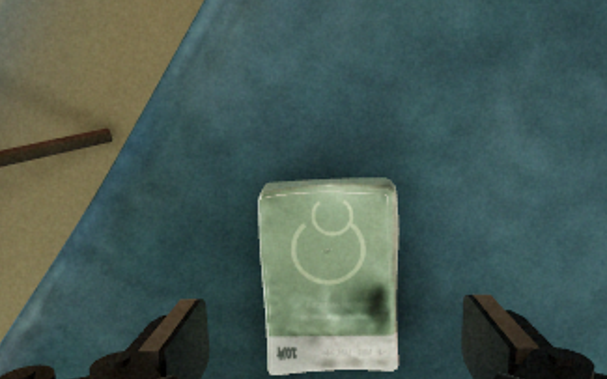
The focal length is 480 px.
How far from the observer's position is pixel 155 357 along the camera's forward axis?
0.111 m

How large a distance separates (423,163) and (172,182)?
0.104 meters

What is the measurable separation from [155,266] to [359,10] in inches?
5.33

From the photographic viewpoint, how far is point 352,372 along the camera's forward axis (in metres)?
0.212

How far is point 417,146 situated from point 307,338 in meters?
0.088

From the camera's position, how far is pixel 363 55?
19.2 cm

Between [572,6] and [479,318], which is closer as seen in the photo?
[479,318]

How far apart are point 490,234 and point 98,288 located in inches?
6.78

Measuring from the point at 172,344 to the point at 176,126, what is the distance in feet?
0.352

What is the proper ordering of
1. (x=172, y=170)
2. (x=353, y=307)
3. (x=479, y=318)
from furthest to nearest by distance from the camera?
(x=172, y=170), (x=353, y=307), (x=479, y=318)

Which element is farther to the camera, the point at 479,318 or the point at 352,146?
the point at 352,146

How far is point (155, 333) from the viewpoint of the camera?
12.1 centimetres

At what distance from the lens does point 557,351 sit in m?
0.099

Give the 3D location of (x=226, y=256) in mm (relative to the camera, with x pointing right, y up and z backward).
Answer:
(-34, -29, -207)

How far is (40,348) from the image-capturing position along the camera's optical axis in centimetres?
21.8

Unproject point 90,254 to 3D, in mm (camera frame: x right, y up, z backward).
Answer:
(-94, -29, -210)

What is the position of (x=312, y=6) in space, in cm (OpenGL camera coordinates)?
(0.3, 7.0, -19.0)

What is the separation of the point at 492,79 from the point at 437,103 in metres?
0.022

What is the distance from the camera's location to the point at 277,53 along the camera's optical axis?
0.635ft

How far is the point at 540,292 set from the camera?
0.203 meters

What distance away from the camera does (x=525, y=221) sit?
0.651 ft

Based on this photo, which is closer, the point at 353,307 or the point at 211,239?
the point at 353,307

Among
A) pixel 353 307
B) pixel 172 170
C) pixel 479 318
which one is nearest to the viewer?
pixel 479 318
